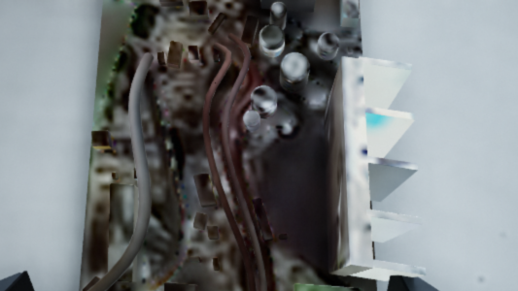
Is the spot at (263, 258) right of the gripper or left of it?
right
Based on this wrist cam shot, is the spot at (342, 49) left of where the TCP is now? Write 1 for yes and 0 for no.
0
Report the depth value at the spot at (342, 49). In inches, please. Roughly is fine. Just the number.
6
